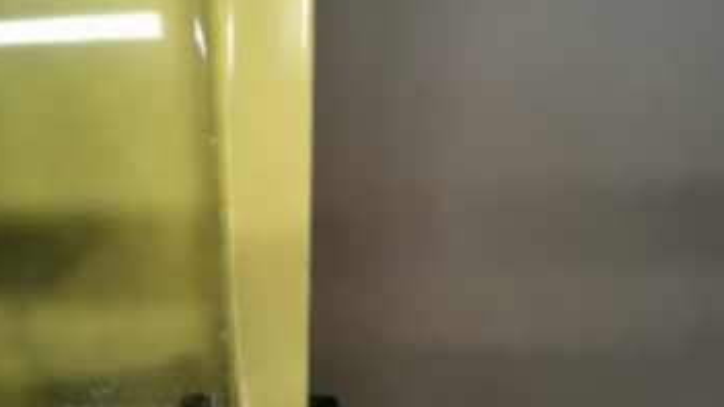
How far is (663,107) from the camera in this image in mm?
111

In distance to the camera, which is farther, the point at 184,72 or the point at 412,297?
the point at 412,297

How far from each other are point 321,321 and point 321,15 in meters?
0.095

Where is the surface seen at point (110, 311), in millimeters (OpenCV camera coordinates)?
(-73, 31, 94)

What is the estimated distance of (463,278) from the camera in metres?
0.121

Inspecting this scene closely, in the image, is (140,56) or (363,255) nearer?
(140,56)

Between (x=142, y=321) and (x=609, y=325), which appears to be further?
(x=609, y=325)

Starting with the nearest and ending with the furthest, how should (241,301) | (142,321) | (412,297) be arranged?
1. (241,301)
2. (142,321)
3. (412,297)

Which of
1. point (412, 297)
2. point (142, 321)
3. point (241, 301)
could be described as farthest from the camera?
point (412, 297)

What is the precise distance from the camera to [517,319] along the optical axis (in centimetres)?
12.9

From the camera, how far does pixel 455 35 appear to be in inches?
3.76

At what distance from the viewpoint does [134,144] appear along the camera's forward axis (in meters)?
0.080

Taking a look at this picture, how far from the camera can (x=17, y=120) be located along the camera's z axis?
0.074m

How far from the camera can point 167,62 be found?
0.075 metres

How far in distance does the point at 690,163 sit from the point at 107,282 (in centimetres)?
17.4

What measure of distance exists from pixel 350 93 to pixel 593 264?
9.6cm

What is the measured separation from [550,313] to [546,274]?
0.015 metres

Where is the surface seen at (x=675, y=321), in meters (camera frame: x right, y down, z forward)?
(0.104, 0.039, 0.137)

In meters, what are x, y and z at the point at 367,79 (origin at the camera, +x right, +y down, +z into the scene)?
(0.001, -0.035, 0.096)

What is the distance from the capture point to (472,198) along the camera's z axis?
11.2cm

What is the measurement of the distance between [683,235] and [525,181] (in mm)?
56

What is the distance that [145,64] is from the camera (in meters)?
0.074
